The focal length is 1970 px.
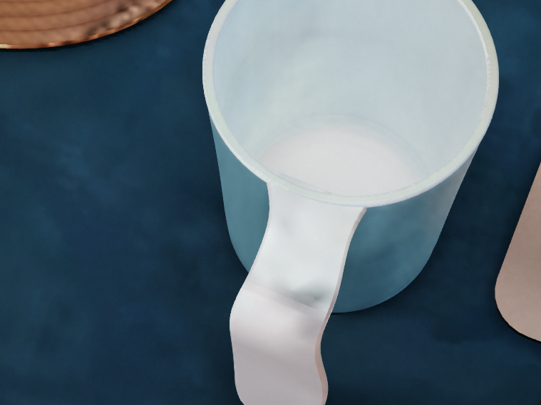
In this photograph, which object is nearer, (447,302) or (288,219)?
(288,219)

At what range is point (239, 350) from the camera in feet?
1.726

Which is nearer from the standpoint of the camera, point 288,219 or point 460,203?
point 288,219

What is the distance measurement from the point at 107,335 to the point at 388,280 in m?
0.087

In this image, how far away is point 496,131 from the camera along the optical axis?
24.48 inches

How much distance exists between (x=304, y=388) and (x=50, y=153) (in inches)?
5.24

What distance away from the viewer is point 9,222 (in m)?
0.606

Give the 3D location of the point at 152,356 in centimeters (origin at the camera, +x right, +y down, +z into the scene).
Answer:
(-3.5, 4.6, 59.0)

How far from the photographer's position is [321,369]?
51.7cm

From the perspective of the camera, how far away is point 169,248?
604 mm

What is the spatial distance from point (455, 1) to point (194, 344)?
0.447 ft

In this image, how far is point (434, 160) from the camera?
0.594 meters

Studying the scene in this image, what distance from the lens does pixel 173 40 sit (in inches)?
24.89

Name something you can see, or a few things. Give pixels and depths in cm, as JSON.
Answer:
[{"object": "light blue mug", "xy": [316, 144], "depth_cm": 61.5}]

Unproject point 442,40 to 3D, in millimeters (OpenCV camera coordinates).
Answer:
(48, -45, 548)

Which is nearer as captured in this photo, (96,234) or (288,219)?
(288,219)

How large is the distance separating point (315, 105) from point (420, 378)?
0.090 meters

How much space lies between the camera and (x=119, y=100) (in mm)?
623
